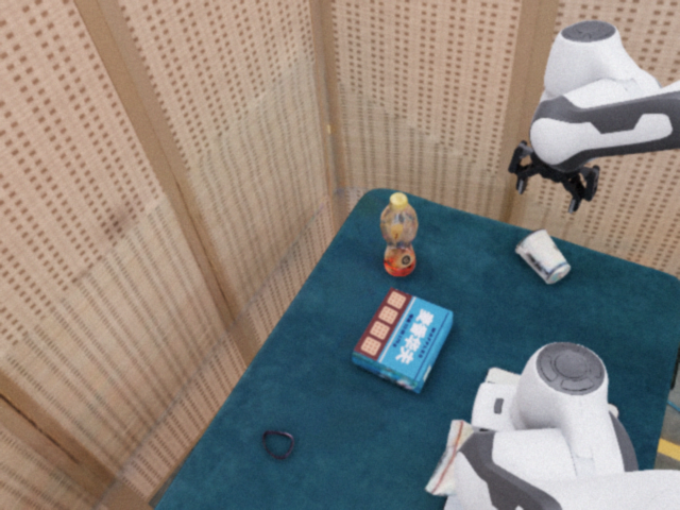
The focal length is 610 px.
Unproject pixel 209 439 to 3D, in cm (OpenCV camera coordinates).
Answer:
(-23.5, 33.3, 109.4)

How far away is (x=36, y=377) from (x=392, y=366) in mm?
683

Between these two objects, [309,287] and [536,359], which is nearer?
[536,359]

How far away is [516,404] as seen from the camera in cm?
72.8

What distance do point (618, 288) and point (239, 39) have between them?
0.907 m

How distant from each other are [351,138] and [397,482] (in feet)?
3.155

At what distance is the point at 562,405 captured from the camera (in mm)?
622

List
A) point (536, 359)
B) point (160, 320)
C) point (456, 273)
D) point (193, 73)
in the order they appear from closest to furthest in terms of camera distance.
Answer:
point (536, 359), point (193, 73), point (456, 273), point (160, 320)

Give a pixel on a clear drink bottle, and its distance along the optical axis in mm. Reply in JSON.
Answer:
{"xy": [392, 224], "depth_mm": 1147}

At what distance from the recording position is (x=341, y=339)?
46.98 inches

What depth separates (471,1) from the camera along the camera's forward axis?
3.953 ft

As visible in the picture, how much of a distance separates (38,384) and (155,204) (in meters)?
0.415

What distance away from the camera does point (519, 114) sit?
4.429ft

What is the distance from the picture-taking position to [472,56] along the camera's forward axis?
129.8 centimetres

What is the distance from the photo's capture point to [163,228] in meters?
1.285

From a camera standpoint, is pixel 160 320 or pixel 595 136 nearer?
pixel 595 136

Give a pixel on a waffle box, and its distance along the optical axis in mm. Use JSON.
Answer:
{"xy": [409, 358], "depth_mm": 1095}

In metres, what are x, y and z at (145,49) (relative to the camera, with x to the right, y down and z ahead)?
(-0.341, -0.359, 1.059)

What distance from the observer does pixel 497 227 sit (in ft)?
4.349

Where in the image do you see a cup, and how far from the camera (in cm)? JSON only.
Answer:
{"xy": [531, 249], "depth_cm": 121.0}
